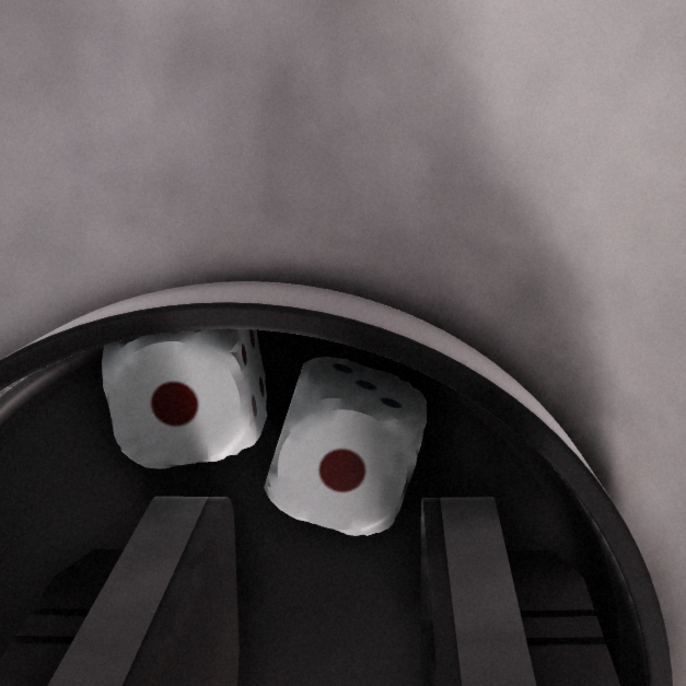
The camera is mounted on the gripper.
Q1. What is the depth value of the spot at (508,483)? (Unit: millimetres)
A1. 117 mm

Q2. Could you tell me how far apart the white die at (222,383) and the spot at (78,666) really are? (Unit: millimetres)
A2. 29 mm

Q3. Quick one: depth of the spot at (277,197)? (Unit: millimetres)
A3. 112 mm

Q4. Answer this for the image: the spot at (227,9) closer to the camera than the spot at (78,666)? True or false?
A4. false

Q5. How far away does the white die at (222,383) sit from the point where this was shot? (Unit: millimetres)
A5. 103 mm

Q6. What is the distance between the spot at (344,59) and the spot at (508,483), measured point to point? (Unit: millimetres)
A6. 45 mm

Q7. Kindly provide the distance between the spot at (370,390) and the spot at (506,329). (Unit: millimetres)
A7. 16 mm

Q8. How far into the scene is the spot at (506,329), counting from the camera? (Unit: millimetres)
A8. 115 mm

